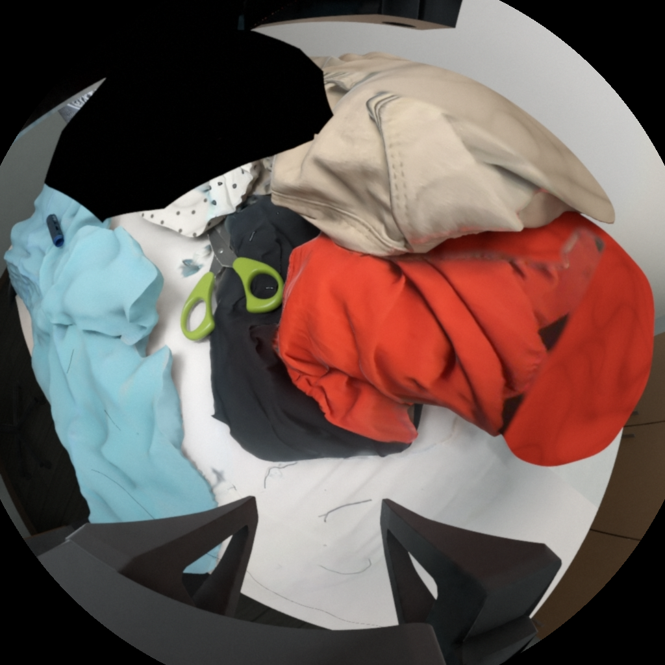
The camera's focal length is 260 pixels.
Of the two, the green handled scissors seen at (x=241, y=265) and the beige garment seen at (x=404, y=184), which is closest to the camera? The beige garment is in front.
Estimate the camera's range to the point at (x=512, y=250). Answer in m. About 0.094 m from the camera.
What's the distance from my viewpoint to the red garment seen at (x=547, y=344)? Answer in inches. That's 3.7 in.
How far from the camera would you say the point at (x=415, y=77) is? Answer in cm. I'd say 7.8 cm.
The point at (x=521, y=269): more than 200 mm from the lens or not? No
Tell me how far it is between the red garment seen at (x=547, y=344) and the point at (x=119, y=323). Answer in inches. Best guess: 11.9 in.
